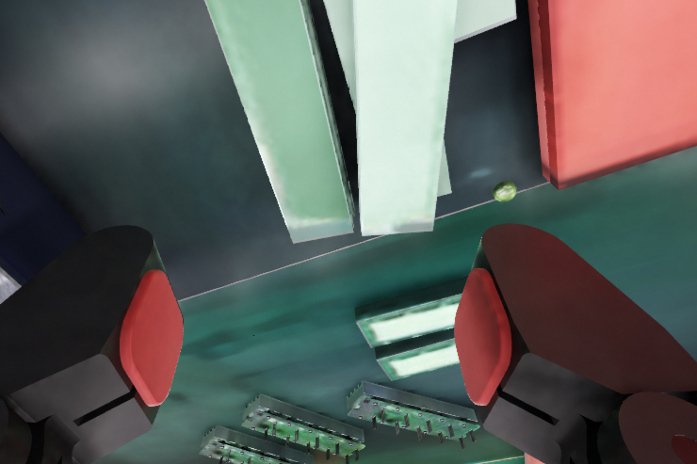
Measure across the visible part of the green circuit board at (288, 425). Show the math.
Actual size ≈ 16.1 cm
Edge pixels: (243, 410), (358, 450)
Size in pixels = √((358 − 243)² + (450 − 410)²) = 122 px
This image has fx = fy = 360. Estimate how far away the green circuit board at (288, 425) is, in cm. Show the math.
Depth = focal length × actual size / size in pixels = 360 × 16.1 / 122 = 47.5 cm
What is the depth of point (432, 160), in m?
0.186
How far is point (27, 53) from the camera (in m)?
0.206
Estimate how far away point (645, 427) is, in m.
0.064
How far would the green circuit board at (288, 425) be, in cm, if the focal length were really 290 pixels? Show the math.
Depth = focal length × actual size / size in pixels = 290 × 16.1 / 122 = 38.3 cm
